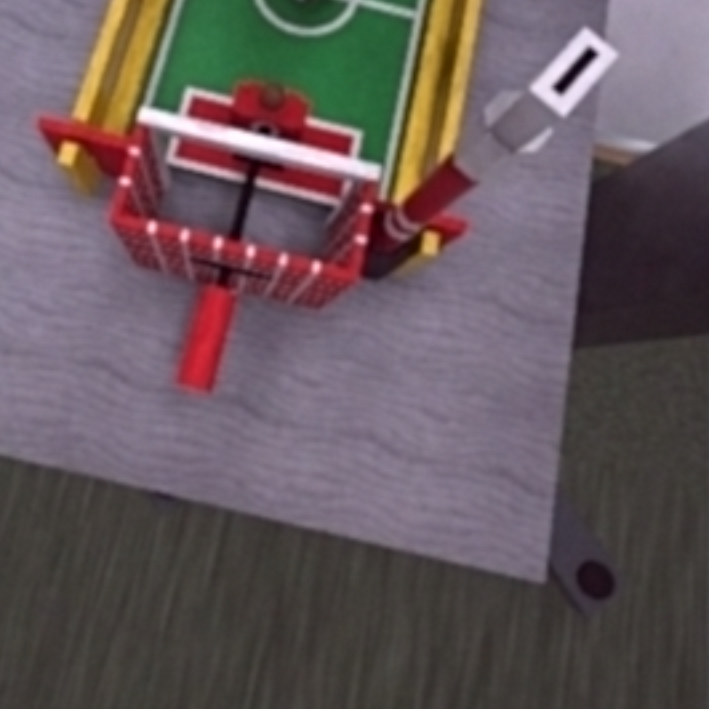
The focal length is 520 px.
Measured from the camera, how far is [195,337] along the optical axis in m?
0.19

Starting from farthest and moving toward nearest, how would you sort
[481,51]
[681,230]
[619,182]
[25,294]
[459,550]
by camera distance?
[619,182]
[681,230]
[481,51]
[459,550]
[25,294]

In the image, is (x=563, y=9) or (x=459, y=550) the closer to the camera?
(x=459, y=550)

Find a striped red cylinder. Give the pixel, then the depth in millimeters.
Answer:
(409,222), 189 millimeters

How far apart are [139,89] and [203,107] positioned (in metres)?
0.03

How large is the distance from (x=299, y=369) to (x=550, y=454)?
0.410 ft

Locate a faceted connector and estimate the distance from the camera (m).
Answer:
(537,113), 0.113 m

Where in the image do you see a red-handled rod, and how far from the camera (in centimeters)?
(201, 379), 18.9 centimeters

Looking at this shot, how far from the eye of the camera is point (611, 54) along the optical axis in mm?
114

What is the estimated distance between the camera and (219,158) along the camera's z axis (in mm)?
233

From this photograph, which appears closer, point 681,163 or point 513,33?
point 513,33

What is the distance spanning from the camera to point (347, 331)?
25.5 cm

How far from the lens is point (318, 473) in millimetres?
247

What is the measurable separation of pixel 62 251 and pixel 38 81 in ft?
0.30

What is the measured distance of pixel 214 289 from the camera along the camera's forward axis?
0.19 m

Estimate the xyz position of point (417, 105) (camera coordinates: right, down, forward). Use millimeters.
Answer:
(29, -122, 252)

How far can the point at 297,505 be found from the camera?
0.797ft

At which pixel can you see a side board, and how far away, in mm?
(459, 17), 245 mm

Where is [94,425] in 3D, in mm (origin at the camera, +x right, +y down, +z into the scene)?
(-118, 33, 220)

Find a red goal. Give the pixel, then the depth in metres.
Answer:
(131, 227), 0.166 metres

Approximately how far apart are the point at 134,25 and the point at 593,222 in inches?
15.09

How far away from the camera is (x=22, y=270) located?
214mm
